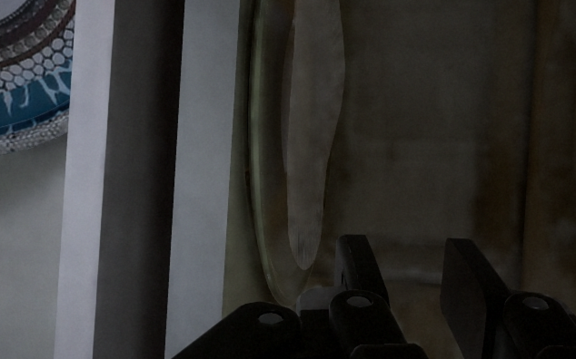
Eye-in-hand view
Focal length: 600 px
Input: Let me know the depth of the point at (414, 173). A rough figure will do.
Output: Roughly 0.59 m from the viewpoint.
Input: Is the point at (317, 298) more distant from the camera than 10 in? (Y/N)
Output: N
